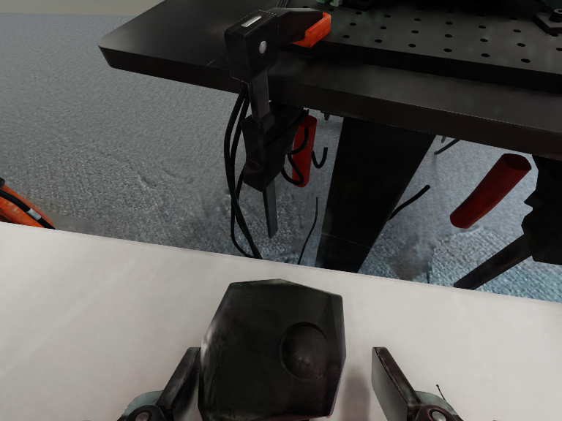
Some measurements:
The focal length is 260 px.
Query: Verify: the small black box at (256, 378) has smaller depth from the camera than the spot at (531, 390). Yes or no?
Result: yes
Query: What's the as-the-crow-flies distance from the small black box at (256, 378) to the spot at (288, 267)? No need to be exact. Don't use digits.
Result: three inches
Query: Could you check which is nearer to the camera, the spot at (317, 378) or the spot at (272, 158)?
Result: the spot at (317, 378)
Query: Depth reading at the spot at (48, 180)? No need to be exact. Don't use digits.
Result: fifty inches
